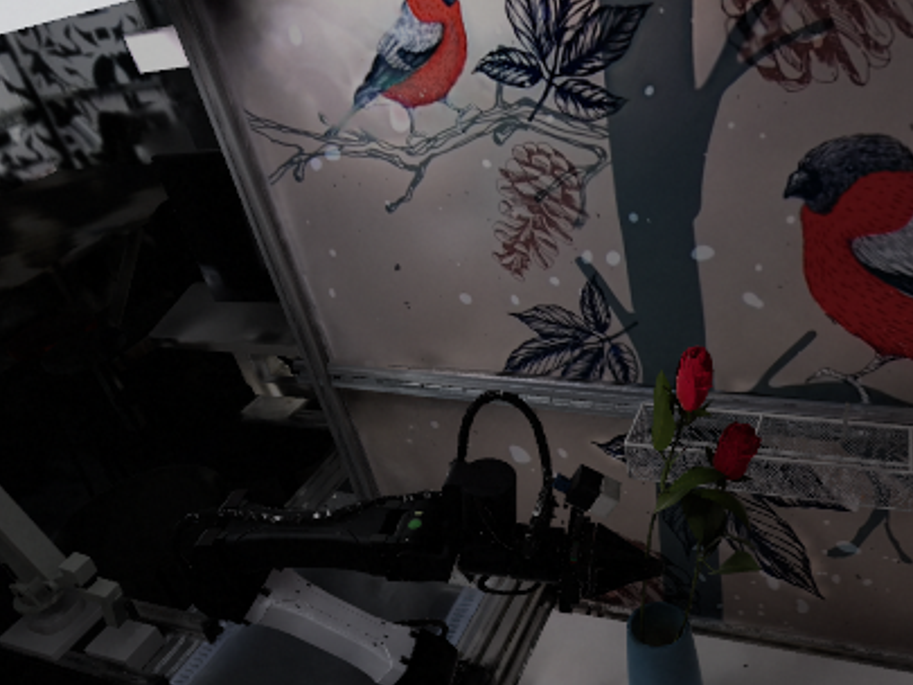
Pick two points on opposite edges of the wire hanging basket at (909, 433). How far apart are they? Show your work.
Actual span ≈ 9.5 cm
Opposite edges: (882, 508), (892, 423)
Span in the image = √((892 − 882)² + (508 − 423)²) = 86 px
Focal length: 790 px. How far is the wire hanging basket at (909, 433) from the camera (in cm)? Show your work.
Distance from the camera = focal length × actual span ÷ span in the image = 790 × 9.5 ÷ 86 = 87.3 cm
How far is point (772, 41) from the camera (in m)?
0.72
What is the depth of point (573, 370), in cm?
102.3
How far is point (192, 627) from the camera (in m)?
1.28
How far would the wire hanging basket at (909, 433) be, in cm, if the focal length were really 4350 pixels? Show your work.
Distance from the camera = focal length × actual span ÷ span in the image = 4350 × 9.5 ÷ 86 = 480.5 cm
